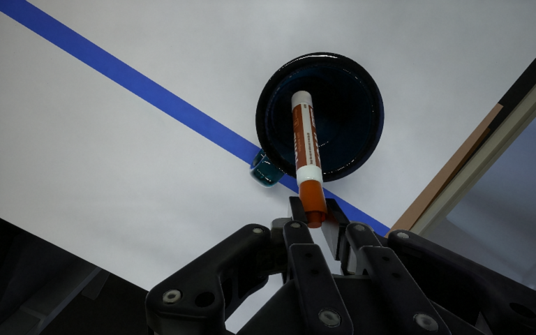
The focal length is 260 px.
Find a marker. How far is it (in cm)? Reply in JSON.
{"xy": [307, 172], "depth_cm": 16.8}
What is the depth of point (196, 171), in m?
0.314
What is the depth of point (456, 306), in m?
0.104
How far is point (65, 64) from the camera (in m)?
0.281
